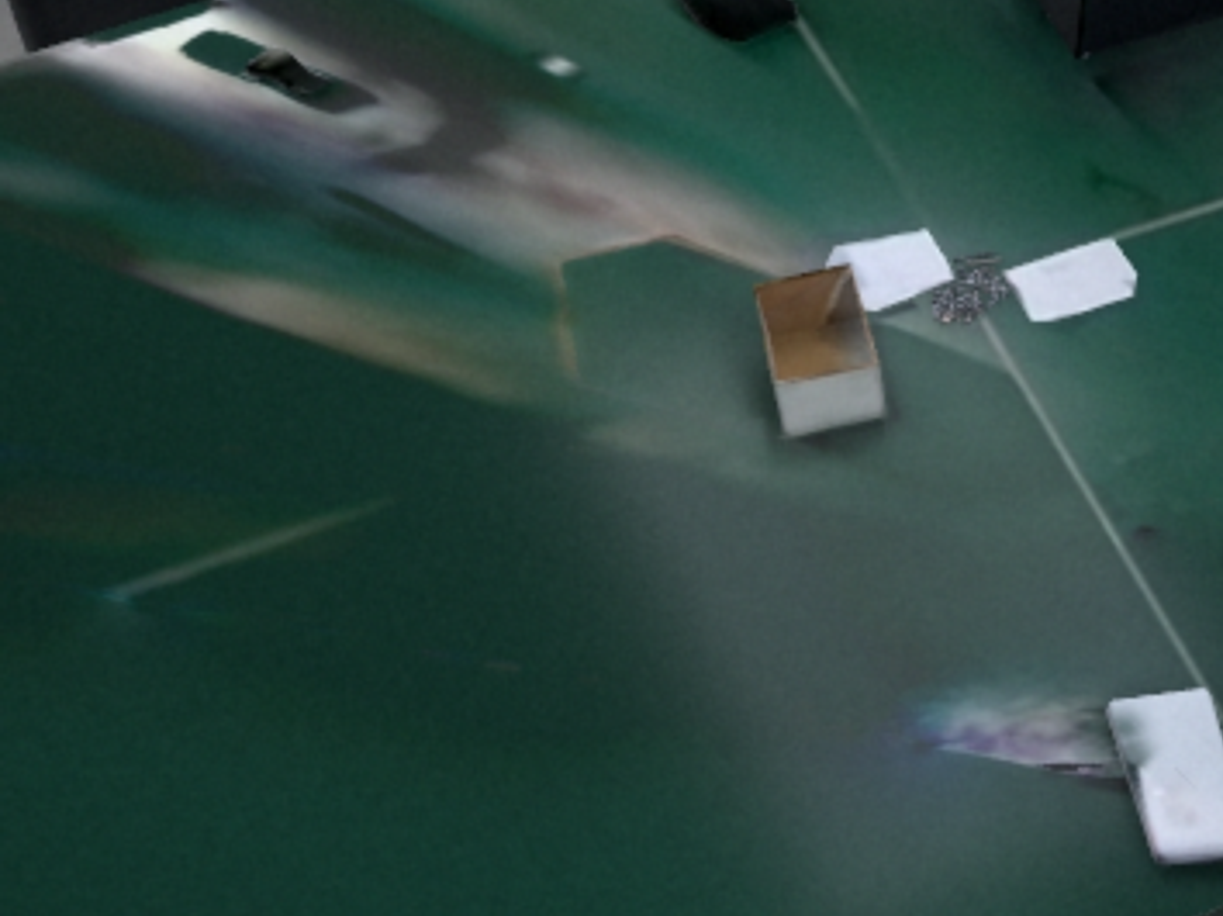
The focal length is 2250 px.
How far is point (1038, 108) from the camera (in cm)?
208.0
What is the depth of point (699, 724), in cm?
172.4
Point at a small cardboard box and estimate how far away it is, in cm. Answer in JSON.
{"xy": [810, 371], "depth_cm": 190.8}
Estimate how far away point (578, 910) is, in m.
1.638
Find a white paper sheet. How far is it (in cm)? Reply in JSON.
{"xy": [1038, 285], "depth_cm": 196.0}
